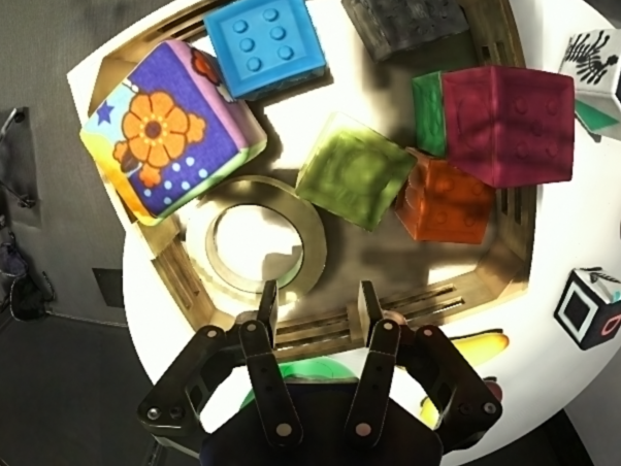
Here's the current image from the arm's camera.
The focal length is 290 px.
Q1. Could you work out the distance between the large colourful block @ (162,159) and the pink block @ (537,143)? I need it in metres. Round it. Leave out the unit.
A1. 0.18

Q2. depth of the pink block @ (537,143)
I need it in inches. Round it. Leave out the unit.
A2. 4

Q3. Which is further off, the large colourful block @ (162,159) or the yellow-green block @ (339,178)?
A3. yellow-green block

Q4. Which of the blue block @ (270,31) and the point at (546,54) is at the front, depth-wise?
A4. blue block @ (270,31)

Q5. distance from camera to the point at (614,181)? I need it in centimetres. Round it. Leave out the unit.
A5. 21

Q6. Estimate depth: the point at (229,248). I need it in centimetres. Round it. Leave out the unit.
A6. 24

